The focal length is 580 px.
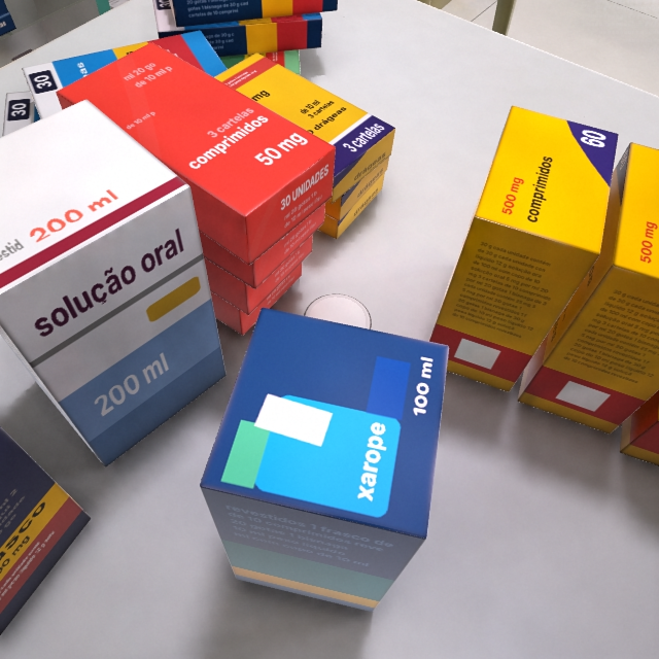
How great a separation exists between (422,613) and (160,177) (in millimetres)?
215

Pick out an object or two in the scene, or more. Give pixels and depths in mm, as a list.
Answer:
- yellow box (513, 311): 273 mm
- blue green box (320, 509): 158 mm

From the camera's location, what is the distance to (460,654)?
25.3 cm

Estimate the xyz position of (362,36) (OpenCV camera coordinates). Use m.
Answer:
(0.030, -0.264, 0.523)

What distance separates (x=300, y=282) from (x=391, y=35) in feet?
0.977

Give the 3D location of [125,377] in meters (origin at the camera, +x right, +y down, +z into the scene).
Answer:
(-0.089, 0.021, 0.253)

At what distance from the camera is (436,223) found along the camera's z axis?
0.397 m

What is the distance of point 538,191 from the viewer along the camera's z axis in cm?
24.8

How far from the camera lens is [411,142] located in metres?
0.444

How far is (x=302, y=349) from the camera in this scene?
18.6cm

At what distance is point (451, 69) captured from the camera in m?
0.502

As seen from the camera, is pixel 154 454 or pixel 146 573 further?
pixel 154 454

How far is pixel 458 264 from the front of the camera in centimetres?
26.2

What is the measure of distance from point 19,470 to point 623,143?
0.466 m

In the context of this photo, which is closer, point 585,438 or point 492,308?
point 492,308

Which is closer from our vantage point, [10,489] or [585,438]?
[10,489]

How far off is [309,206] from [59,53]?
355 mm

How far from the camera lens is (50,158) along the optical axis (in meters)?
0.213
